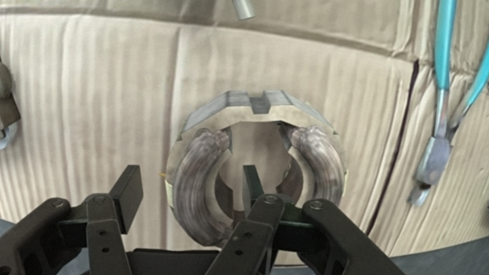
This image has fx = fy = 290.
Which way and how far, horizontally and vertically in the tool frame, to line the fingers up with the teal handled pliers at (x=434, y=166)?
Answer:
19.1 cm to the right, 1.3 cm down
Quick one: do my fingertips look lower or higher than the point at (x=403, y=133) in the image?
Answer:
lower
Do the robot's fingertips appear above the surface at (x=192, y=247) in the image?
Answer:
yes
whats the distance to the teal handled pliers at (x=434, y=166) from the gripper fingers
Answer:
19.2 cm
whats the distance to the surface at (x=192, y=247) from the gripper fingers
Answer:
8.4 cm
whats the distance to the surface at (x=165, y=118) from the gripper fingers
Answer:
4.4 cm
